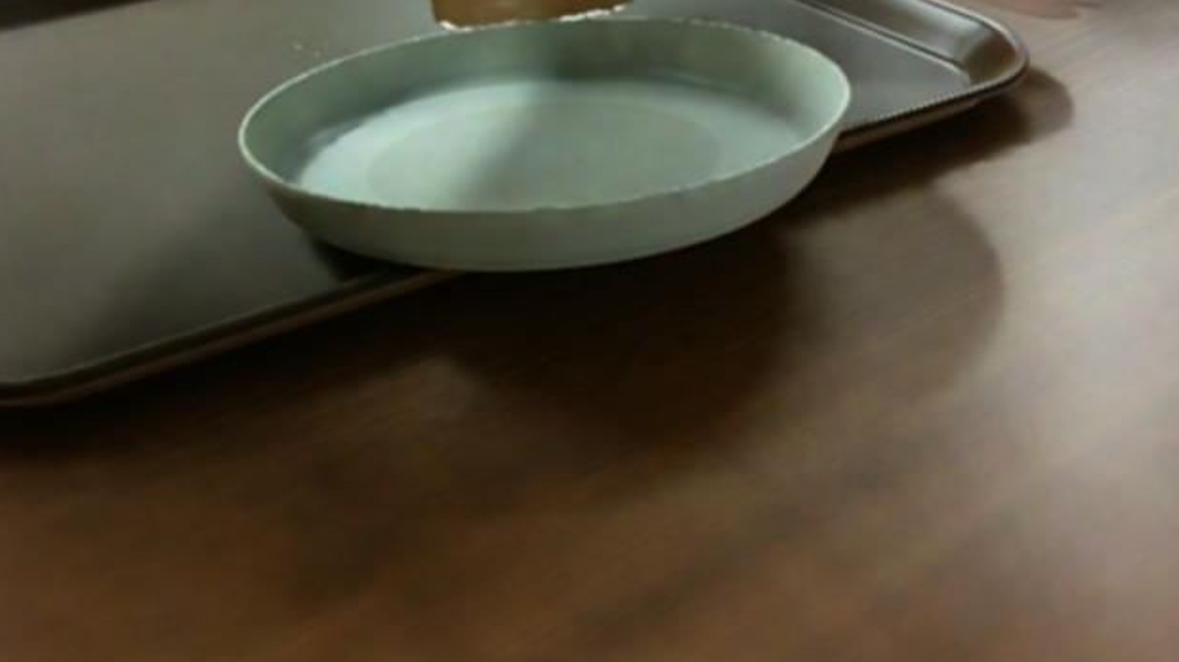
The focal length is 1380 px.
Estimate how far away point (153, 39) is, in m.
0.57
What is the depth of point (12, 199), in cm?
45.2
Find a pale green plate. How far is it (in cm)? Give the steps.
Location: (516, 130)
Endpoints: (248, 167), (844, 121)
Size in the image = √((844 - 248)² + (167 - 121)²) = 598 px
True size ≈ 18.1 cm
Depth = focal length × true size / size in the image = 1380 × 18.1 / 598 = 41.8 cm
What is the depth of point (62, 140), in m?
0.49
